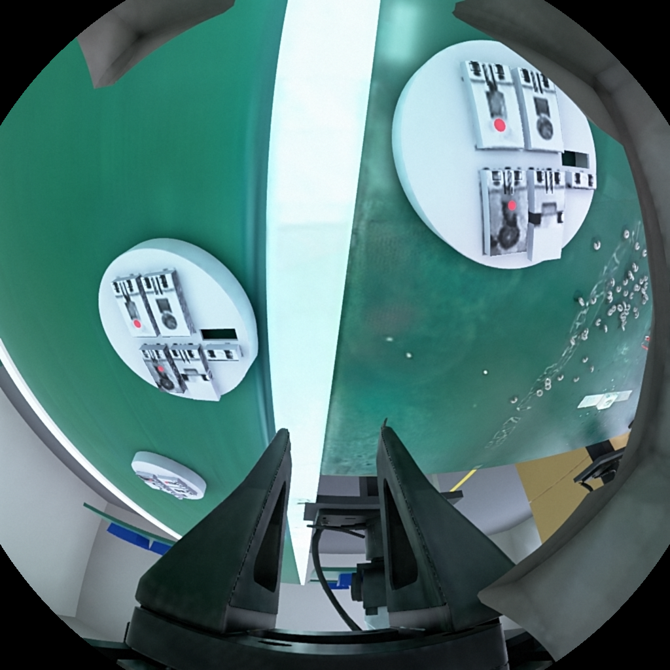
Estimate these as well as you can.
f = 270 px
- range to the surface at (378, 352) (inches): 6.1
- point-to-point distance the surface at (419, 430)–the white round disc at (161, 273) (inches): 8.1
- closer: the surface at (555, 233) or the surface at (351, 623): surface at (555, 233)
- the white round disc at (161, 273) z distance from camera (inches): 4.3
- d(the surface at (378, 352), the surface at (351, 623)) (inches): 15.0
- distance from camera to the surface at (419, 430) (inches): 8.0
- the surface at (237, 375) z-depth (inches): 5.9
- the surface at (164, 299) observed depth (inches): 4.5
